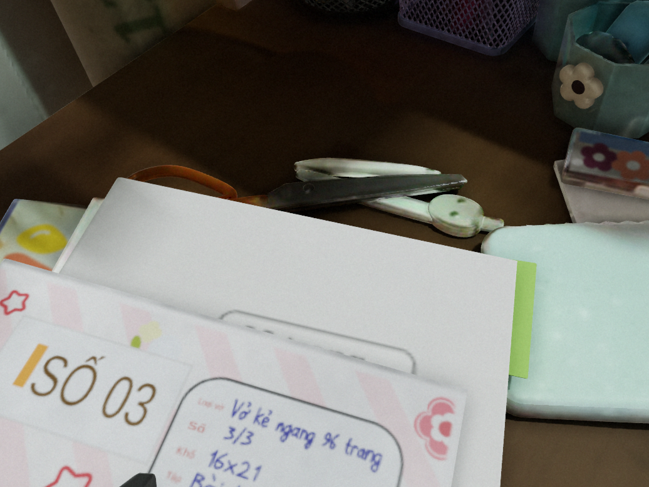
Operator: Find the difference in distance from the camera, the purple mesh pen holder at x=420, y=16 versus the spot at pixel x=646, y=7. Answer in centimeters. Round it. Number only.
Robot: 7
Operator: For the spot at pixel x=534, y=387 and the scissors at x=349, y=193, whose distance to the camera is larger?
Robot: scissors at x=349, y=193
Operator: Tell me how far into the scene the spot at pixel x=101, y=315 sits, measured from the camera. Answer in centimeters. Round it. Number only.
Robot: 20
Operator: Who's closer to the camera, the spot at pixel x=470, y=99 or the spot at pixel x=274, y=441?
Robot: spot at pixel x=274, y=441
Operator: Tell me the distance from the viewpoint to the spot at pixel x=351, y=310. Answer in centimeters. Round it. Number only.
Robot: 21
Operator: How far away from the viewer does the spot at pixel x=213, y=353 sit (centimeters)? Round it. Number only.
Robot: 19
